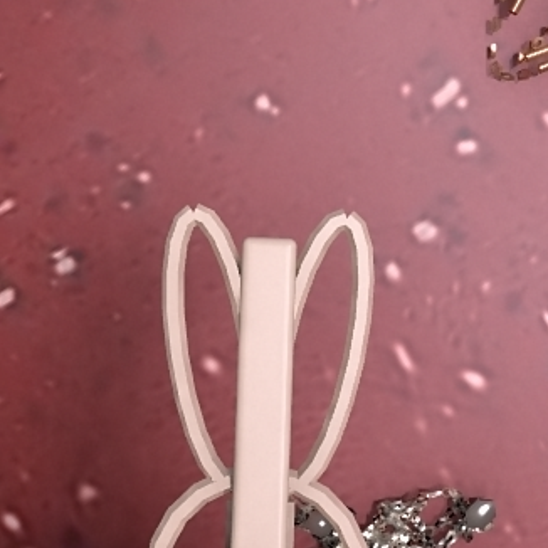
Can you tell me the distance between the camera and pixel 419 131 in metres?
0.189

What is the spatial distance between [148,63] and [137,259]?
3.0 centimetres

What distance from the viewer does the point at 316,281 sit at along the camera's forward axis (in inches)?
7.55

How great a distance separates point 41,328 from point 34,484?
0.024 meters

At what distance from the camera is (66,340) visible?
194 mm

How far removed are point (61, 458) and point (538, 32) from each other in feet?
0.317

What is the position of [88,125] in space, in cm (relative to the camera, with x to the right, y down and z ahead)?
(-2.8, -2.2, 19.1)

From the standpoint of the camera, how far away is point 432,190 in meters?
0.190

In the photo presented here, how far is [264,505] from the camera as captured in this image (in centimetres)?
10.9

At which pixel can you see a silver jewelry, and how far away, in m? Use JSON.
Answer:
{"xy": [474, 516], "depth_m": 0.190}

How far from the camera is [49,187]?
192 mm

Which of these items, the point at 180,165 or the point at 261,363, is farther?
the point at 180,165

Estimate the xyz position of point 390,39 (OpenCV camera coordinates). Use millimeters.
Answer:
(17, -35, 188)

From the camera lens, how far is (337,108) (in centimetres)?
18.9

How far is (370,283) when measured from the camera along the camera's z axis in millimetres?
111

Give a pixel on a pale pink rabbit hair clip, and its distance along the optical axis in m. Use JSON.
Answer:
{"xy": [268, 311], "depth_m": 0.110}

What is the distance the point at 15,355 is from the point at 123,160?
3.4 centimetres

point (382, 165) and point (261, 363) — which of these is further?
point (382, 165)
